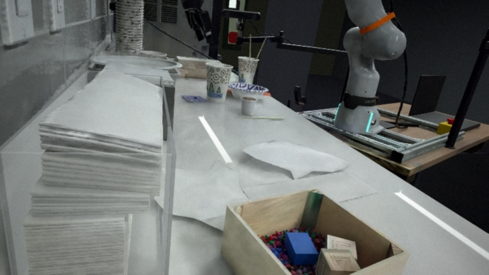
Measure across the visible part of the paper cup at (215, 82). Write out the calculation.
Physical size ≈ 7.2 cm
Edges: (206, 82), (229, 82)
Size in pixels = 229 − 206 = 23 px
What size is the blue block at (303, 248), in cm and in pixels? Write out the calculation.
Physical size ≈ 3.2 cm
Edges: (286, 248), (315, 248)
Size in pixels = 315 − 286 = 29 px
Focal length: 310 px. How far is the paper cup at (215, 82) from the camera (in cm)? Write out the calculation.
Depth = focal length × physical size / size in pixels = 310 × 7.2 / 23 = 97.0 cm
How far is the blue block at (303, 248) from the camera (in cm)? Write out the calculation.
Depth = focal length × physical size / size in pixels = 310 × 3.2 / 29 = 34.2 cm
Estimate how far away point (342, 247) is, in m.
0.33
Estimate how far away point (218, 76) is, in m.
0.97
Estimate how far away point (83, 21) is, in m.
0.68
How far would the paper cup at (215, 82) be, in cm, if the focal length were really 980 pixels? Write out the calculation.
Depth = focal length × physical size / size in pixels = 980 × 7.2 / 23 = 306.8 cm
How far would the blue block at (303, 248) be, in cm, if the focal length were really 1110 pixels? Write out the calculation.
Depth = focal length × physical size / size in pixels = 1110 × 3.2 / 29 = 122.5 cm
